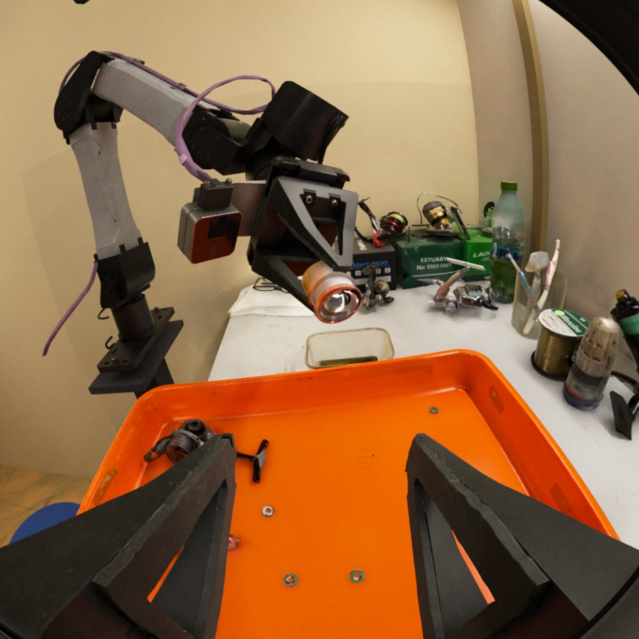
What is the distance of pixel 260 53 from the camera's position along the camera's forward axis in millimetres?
561

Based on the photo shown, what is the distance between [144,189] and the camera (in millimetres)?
671

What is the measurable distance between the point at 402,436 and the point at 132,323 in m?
0.41

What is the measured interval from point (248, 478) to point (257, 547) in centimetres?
7.5

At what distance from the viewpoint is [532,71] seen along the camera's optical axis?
385 mm

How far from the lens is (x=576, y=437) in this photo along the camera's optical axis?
25.6 cm

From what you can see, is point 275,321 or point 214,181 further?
point 275,321

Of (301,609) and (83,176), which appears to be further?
(83,176)

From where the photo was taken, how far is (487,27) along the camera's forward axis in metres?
0.46

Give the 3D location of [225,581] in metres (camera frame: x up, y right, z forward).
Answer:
(-0.197, -0.070, 0.187)

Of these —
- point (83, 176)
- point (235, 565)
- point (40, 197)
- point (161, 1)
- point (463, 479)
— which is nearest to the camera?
point (463, 479)

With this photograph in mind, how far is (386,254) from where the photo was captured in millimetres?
621

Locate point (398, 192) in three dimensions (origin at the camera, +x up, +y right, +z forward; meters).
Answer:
(0.298, 0.185, 0.728)

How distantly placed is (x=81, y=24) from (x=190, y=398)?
961mm

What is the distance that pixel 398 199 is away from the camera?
735 mm

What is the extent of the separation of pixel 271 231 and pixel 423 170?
1.984 feet

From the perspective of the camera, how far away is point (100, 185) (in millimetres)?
357
